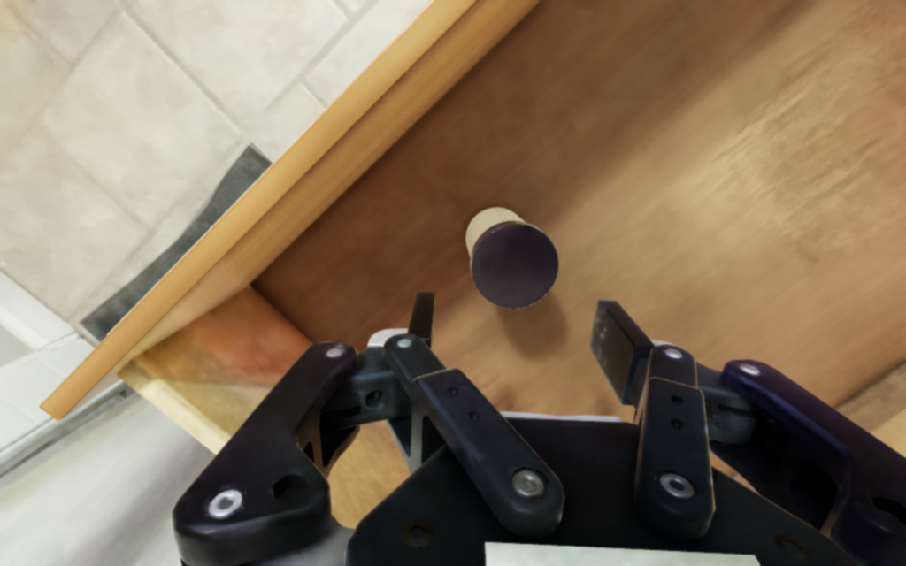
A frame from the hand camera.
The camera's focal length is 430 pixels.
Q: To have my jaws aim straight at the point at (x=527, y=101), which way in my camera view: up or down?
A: up
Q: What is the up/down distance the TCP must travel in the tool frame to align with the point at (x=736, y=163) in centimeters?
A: up 4.2
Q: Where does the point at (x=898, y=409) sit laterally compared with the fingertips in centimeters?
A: right 29.8
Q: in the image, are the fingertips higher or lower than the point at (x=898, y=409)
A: Higher.
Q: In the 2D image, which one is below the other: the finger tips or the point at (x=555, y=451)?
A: The point at (x=555, y=451).
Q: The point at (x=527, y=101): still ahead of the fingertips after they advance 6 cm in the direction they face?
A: Yes.
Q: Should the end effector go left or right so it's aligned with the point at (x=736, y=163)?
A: right
